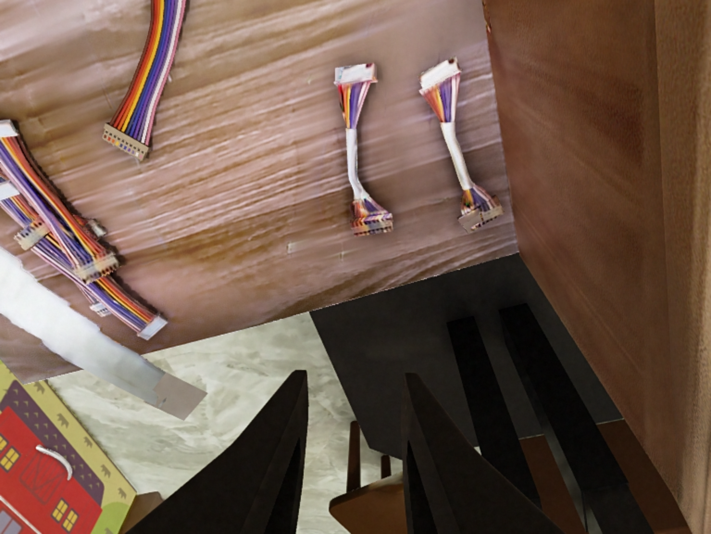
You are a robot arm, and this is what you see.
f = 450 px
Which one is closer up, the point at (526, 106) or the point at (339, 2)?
the point at (526, 106)
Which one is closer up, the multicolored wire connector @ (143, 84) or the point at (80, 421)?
the multicolored wire connector @ (143, 84)
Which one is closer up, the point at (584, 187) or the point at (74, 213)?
the point at (584, 187)
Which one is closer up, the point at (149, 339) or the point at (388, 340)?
the point at (149, 339)
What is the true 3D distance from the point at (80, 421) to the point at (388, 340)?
40.4 in
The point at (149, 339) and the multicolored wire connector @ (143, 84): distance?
7.4 in
